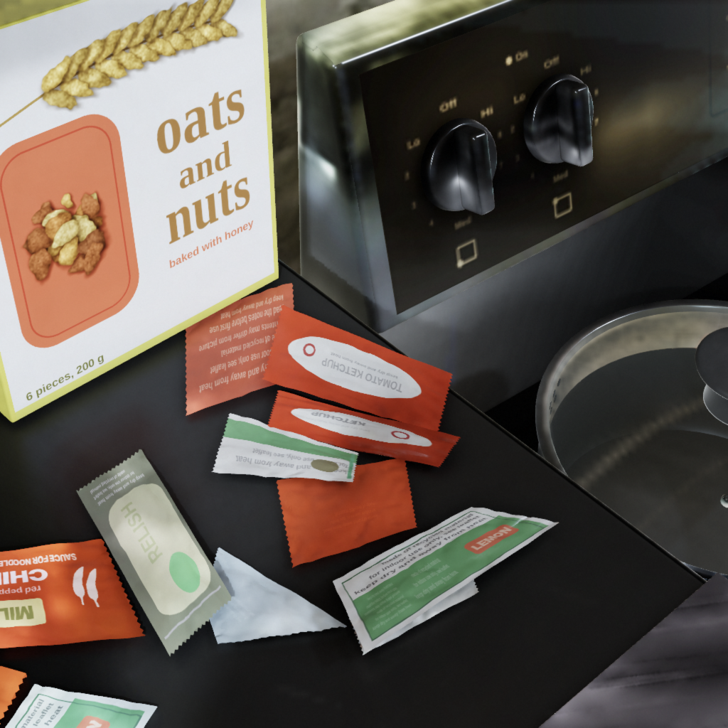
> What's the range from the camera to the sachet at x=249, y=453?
Somewhere near 47.2 cm.
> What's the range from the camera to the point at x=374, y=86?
Somewhere near 59.7 cm.
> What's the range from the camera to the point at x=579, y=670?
Somewhere near 41.4 cm.
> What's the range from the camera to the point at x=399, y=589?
Somewhere near 42.2 cm.
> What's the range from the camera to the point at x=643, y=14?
Somewhere near 69.3 cm.
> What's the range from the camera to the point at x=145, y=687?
Somewhere near 40.3 cm.
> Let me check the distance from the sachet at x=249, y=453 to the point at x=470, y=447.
approx 8.4 cm
